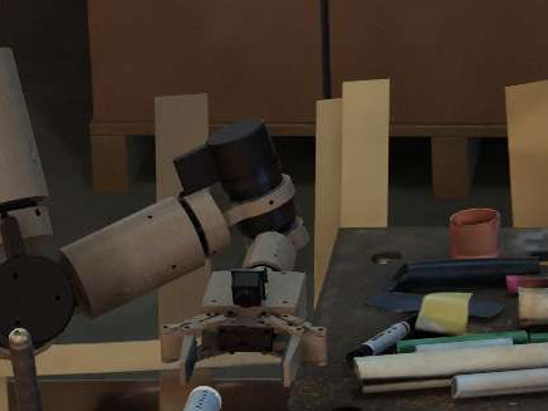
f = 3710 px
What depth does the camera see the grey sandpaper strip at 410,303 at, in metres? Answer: 3.61
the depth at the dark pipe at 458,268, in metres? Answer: 3.65
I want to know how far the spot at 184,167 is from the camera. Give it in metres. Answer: 3.29
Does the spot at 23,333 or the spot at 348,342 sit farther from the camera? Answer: spot at 348,342
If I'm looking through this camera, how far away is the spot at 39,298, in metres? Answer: 3.14
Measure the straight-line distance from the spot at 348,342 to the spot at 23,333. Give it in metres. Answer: 0.83
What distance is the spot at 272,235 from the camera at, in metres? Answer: 3.28
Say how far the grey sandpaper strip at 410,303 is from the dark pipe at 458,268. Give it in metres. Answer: 0.07
